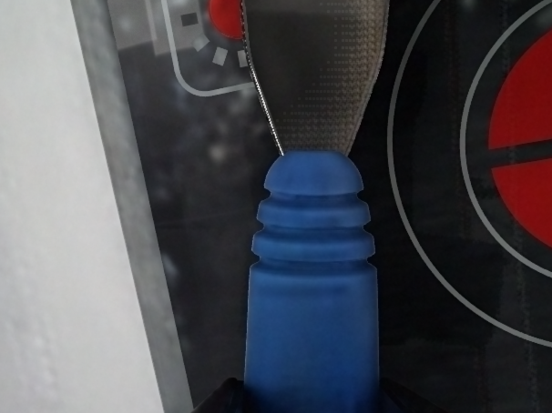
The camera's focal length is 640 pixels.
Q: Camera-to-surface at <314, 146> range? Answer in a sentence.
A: The surface at <314, 146> has a depth from the camera of 9.6cm.
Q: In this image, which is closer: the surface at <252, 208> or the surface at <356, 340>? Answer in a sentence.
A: Comparing the surface at <252, 208> and the surface at <356, 340>, the smaller distance from the camera belongs to the surface at <356, 340>.
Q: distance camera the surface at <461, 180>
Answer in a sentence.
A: Seen from the camera, the surface at <461, 180> lies at a depth of 13.0cm.
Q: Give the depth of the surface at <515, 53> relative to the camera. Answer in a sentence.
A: The camera is separated from the surface at <515, 53> by 12.6cm.
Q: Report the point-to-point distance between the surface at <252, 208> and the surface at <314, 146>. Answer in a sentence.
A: The 3D distance between the surface at <252, 208> and the surface at <314, 146> comes to 4.1cm.
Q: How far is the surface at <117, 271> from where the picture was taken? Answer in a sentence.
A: Looking through the camera, the surface at <117, 271> is about 14.2cm away.
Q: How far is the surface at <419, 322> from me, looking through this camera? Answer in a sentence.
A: The distance between the lens and the surface at <419, 322> is 13.6cm.
